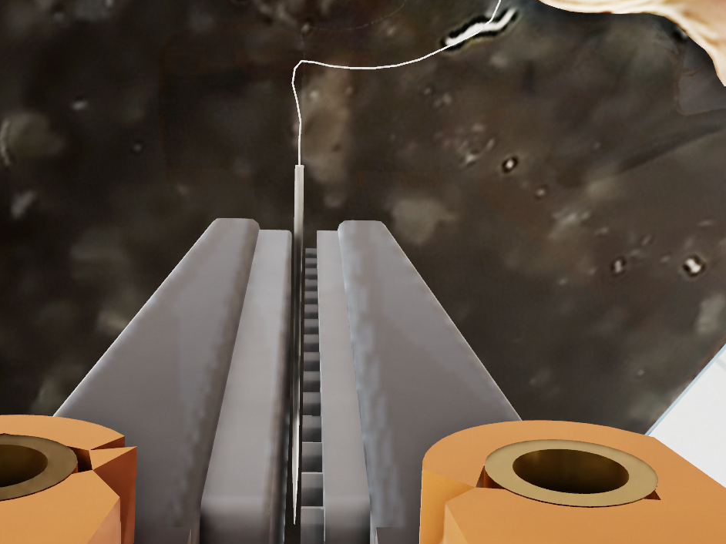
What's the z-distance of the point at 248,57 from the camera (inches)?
6.4
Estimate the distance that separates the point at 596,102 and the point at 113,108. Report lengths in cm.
6.7
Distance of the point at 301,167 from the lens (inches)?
4.3
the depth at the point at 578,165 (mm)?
169
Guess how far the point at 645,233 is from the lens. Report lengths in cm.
17.2
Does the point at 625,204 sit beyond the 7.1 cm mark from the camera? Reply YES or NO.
YES.
